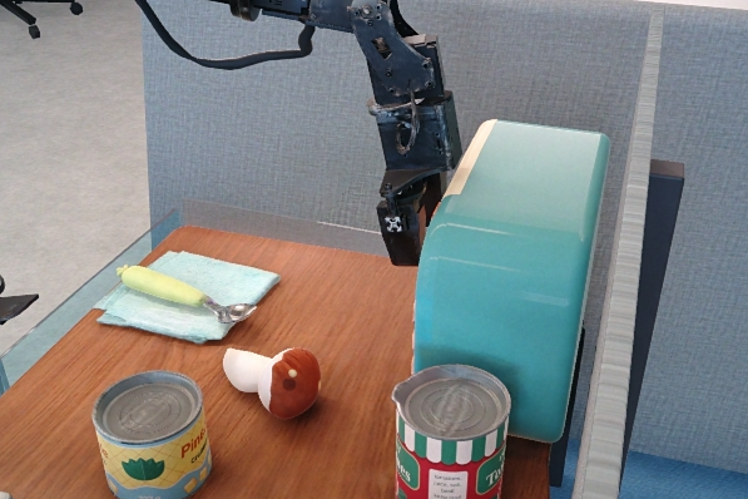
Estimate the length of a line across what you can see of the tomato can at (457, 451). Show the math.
Actual span ~ 6.4 cm
Edge pixels: (396, 454), (504, 449)
Apparent span = sqrt((504 - 396)**2 + (454 - 449)**2) = 108 px
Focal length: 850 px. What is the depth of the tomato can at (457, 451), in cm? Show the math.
Distance from the camera = focal length * actual span / apparent span = 850 * 6.4 / 108 = 50.4 cm
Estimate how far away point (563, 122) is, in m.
0.773
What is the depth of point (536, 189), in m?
0.558
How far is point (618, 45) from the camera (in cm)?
73.8
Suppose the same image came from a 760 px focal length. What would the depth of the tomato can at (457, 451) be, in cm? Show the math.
Distance from the camera = focal length * actual span / apparent span = 760 * 6.4 / 108 = 45.0 cm
